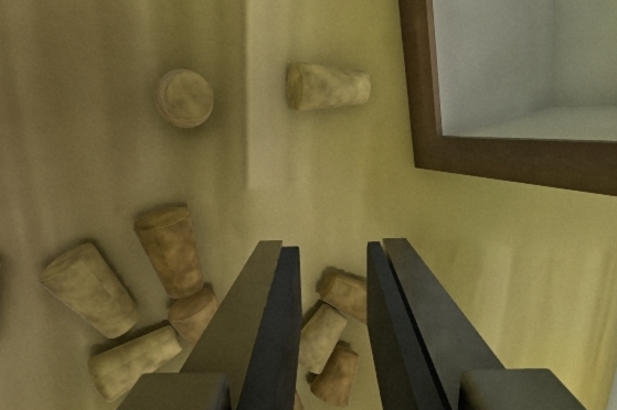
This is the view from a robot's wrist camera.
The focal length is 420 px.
The estimate for the length of the tan cork seen at (78, 271) is 3.9 centimeters.
The distance from the camera to the tan cork seen at (78, 271) is 15.8 centimeters.
In this image, the depth of the brown cork seen at (174, 263) is roughly 17.1 centimeters.
The brown cork seen at (174, 263) and the tan cork seen at (78, 271) sit about 3.4 centimeters from each other.
